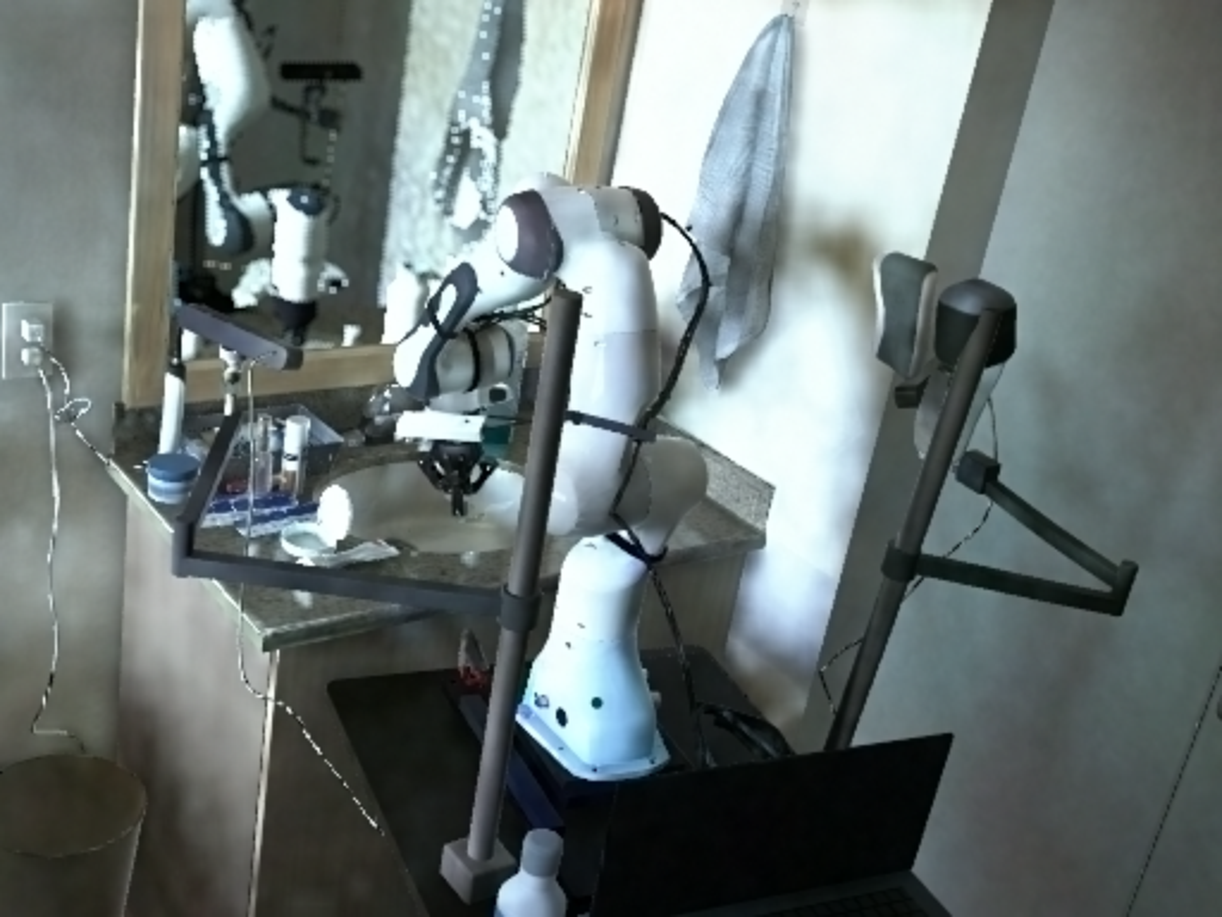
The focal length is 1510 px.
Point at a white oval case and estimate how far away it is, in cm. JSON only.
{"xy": [335, 500], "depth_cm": 217.0}
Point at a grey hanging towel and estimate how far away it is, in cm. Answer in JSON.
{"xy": [743, 292], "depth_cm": 235.6}
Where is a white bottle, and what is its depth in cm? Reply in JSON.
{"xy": [545, 848], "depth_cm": 159.4}
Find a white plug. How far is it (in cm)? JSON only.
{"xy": [29, 357], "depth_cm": 216.2}
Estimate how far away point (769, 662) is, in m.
2.49
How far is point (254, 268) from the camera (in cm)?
234.4
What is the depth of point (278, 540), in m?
2.16
